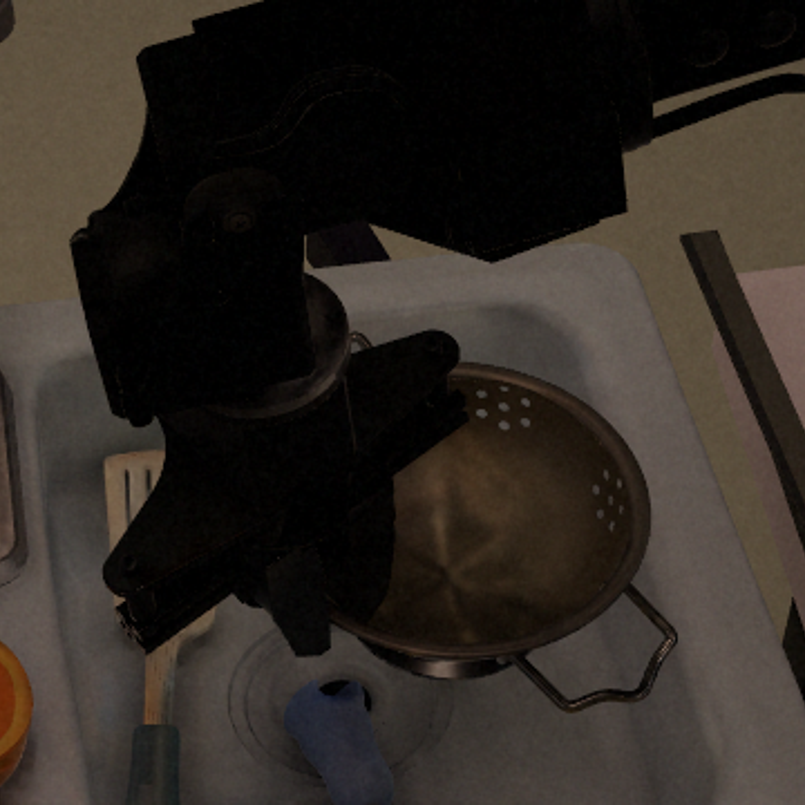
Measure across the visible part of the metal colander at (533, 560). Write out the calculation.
Real span ≈ 7.7 cm
Opposite edges: (469, 679), (609, 422)
Span in the image = sqrt((609 - 469)^2 + (679 - 422)^2) = 293 px
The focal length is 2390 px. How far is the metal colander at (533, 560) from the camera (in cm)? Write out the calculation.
Distance = focal length * real span / span in the image = 2390 * 7.7 / 293 = 62.8 cm
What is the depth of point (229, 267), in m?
0.467
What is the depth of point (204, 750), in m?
0.717
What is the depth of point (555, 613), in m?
0.620
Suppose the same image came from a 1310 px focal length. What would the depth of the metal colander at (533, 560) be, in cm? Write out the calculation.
Distance = focal length * real span / span in the image = 1310 * 7.7 / 293 = 34.4 cm
